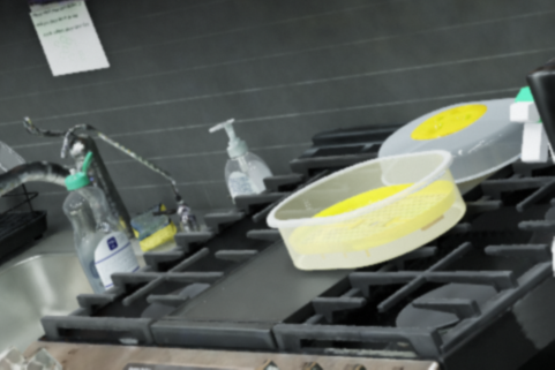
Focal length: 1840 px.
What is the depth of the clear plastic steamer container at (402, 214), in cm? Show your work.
Actual span ≈ 21.3 cm
Edge pixels: (283, 241), (455, 184)
Span in pixels = √((455 - 283)² + (241 - 184)²) = 181 px
Depth = focal length · actual span / span in pixels = 1840 · 21.3 / 181 = 216.5 cm
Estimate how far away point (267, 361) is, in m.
1.872
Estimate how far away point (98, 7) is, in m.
2.996
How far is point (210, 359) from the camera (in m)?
2.031
